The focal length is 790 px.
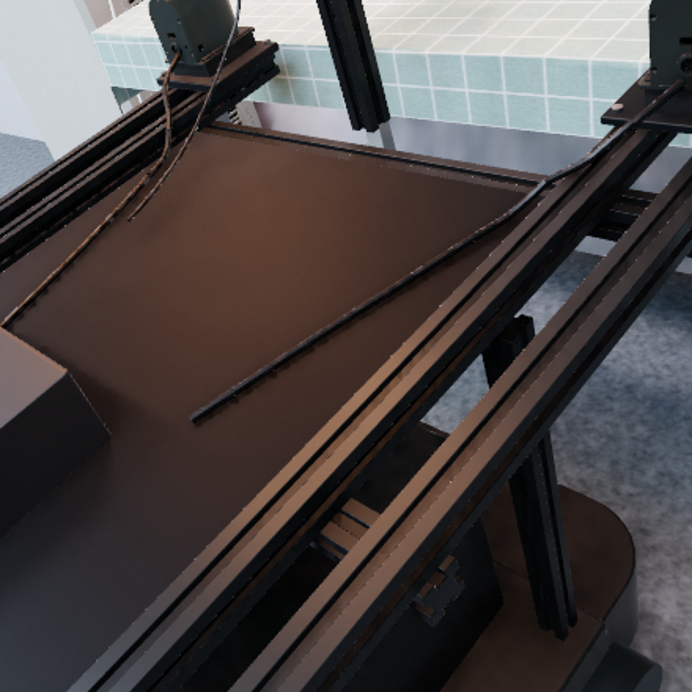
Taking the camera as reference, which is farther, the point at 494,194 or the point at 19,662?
the point at 494,194

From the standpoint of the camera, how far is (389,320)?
1.902 feet

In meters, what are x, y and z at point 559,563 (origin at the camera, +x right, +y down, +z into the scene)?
(0.210, 0.216, 0.804)

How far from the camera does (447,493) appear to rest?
425mm

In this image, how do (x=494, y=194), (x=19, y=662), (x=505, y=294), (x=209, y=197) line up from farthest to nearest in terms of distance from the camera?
(x=209, y=197), (x=494, y=194), (x=505, y=294), (x=19, y=662)

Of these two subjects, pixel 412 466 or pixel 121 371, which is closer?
pixel 121 371

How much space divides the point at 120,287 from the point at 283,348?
0.213 metres

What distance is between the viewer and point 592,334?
484mm

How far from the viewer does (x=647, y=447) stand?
4.360 feet

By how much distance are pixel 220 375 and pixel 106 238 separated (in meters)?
0.290

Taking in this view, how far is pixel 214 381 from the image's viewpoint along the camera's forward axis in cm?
58.0

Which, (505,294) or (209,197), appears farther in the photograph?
(209,197)

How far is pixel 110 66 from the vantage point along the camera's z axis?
1.333m

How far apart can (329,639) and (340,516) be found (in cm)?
10.3

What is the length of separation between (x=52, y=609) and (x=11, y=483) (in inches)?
3.70

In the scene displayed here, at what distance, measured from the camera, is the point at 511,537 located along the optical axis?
1.044 metres

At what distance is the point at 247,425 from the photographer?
0.537m

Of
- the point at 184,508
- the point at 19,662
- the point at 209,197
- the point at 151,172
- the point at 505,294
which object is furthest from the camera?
the point at 151,172

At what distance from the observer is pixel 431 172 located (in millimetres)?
727

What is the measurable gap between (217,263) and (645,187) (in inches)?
43.05

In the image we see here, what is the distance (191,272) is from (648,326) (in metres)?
1.085

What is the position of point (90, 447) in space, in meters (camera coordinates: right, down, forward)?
(-0.182, 0.072, 0.550)

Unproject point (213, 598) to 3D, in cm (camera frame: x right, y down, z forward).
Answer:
(-7.0, 13.3, 41.3)
